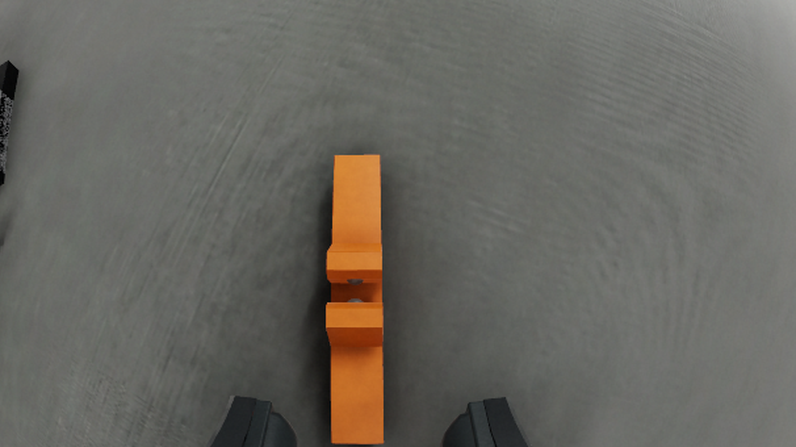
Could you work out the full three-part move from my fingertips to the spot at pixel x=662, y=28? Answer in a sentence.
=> In gripper coordinates, the offset from the fingertips to the spot at pixel x=662, y=28 is 0.177 meters right, 0.106 meters up and 0.153 meters forward.
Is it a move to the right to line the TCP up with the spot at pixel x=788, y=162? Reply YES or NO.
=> YES
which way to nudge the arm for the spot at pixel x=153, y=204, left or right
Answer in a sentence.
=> Horizontally, the spot at pixel x=153, y=204 is offset from the gripper to the left.
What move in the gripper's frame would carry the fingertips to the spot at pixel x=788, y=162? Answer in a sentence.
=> It's 0.260 meters right, 0.045 meters up and 0.091 meters forward in the gripper's frame.
